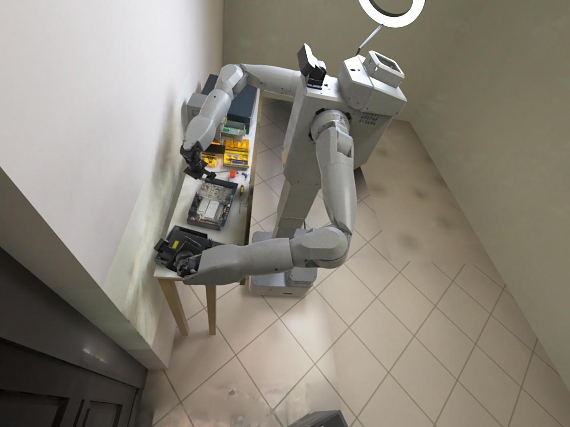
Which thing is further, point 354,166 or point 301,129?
point 354,166

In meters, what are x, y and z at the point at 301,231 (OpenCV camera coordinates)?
(0.138, 0.153, 2.192)

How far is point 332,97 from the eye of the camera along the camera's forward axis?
981mm

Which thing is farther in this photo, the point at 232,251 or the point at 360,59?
the point at 360,59

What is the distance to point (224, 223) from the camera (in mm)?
1248

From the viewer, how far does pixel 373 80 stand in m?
0.941

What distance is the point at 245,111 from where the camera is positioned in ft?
5.485

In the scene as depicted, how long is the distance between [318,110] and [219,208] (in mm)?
653

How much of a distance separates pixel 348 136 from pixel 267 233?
1.441 metres

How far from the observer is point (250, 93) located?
180.6 centimetres

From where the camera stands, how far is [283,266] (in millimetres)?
748

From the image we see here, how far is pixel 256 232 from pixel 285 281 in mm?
499

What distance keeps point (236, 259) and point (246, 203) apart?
2.202 feet

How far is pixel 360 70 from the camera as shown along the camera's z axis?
98.8cm

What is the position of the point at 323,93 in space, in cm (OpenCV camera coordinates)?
(14.8, -45.8, 98.3)

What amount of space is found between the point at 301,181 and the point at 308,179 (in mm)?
37

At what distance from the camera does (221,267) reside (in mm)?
740

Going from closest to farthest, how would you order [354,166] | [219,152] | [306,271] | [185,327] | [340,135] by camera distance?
[340,135] < [354,166] < [219,152] < [185,327] < [306,271]

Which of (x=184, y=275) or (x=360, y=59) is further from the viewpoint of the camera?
(x=360, y=59)

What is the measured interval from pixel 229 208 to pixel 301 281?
0.946 metres

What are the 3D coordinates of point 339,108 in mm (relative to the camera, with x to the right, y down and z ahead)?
(215, -411, 1009)

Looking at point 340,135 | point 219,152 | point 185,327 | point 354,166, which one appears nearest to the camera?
point 340,135

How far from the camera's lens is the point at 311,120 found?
1046 millimetres
